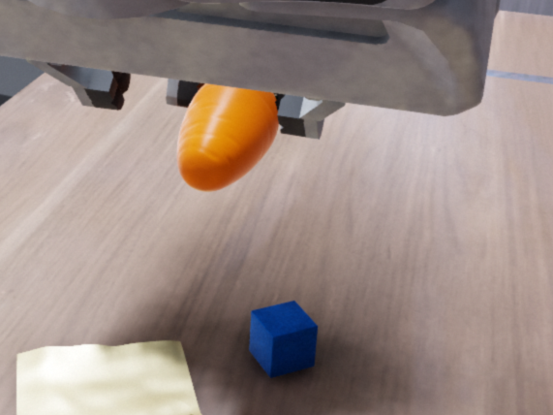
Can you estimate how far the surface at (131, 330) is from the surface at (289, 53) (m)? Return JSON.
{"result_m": 0.260}
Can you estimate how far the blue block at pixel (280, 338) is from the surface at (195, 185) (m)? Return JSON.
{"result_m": 0.132}
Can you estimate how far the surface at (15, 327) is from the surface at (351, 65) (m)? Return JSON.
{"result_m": 0.290}
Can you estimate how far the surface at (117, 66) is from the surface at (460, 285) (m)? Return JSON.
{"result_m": 0.311}
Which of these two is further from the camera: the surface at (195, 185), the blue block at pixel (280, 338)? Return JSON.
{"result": "blue block at pixel (280, 338)"}
